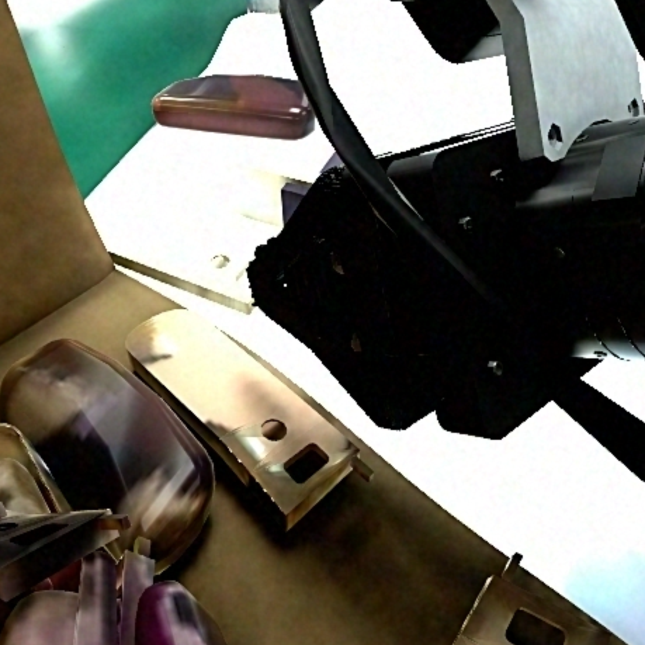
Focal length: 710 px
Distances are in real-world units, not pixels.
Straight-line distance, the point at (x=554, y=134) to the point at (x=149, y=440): 6.1in.
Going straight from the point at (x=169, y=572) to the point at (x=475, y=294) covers 6.6in.
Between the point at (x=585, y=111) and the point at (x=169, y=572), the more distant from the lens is the point at (x=169, y=572).
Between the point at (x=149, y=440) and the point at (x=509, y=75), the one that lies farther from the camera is the point at (x=149, y=440).
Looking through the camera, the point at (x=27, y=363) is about 10.3in away.
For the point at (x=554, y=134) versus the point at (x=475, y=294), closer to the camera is the point at (x=475, y=294).
